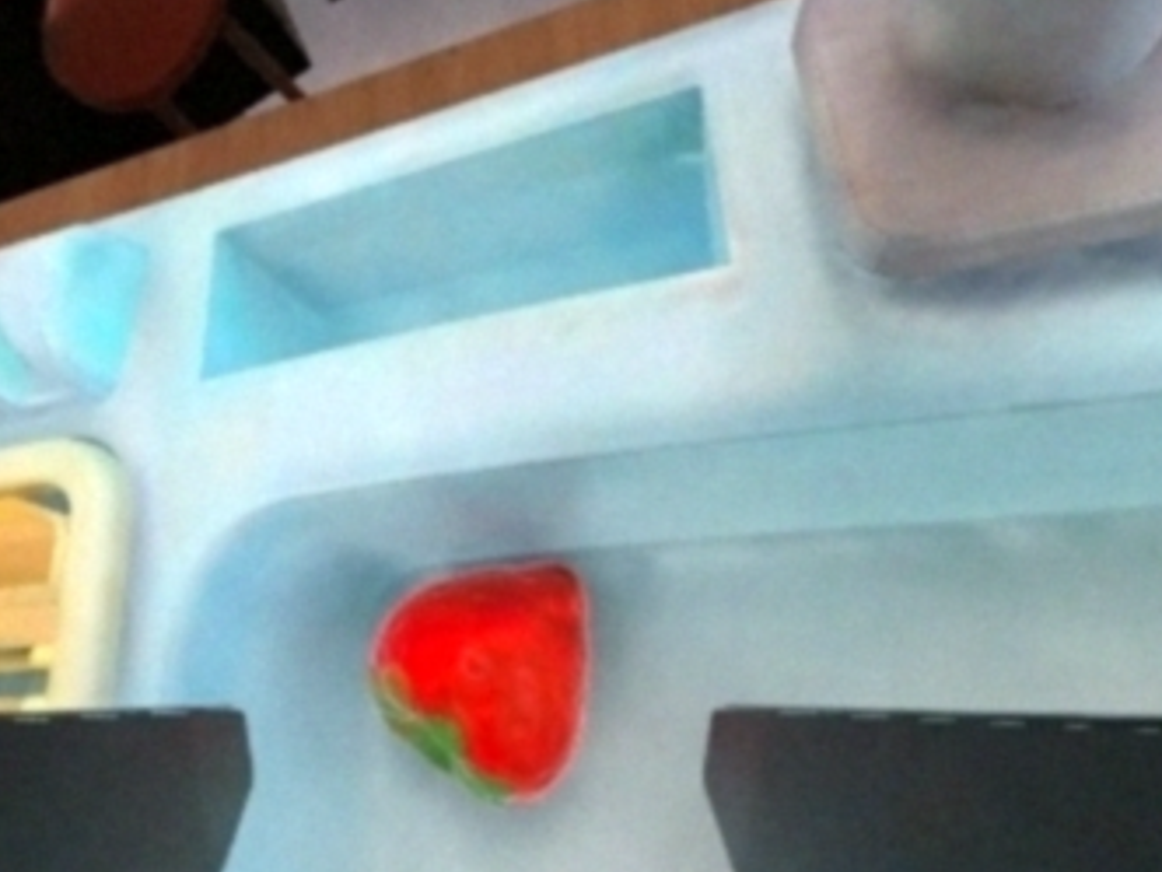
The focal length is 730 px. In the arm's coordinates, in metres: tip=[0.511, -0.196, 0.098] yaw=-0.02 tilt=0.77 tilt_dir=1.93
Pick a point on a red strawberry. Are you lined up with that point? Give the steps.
Red strawberry: pixel (449, 646)
Going straight down, the gripper lands at: (542, 724)
Gap right in the image ≈ -0.014 m
Gap up in the image ≈ 0.012 m
Image right, in the arm's axes = (cos(yaw), sin(yaw)) = (cos(-0.02), sin(-0.02)) = (1.000, -0.020)
Image up, in the arm's axes = (-sin(yaw), cos(yaw)) = (0.020, 1.000)
Move = gap right * image right + gap up * image up = -0.014 * (1.000, -0.020) + 0.012 * (0.020, 1.000) = (-0.014, 0.012) m
New position = tip + move = (0.511, -0.196) + (-0.014, 0.012) = (0.497, -0.184) m
Distance to move = sqrt((-0.014)^2 + 0.012^2) = 0.018 m
Lined up (within 0.02 m)? 0.018 < 0.02, so yes
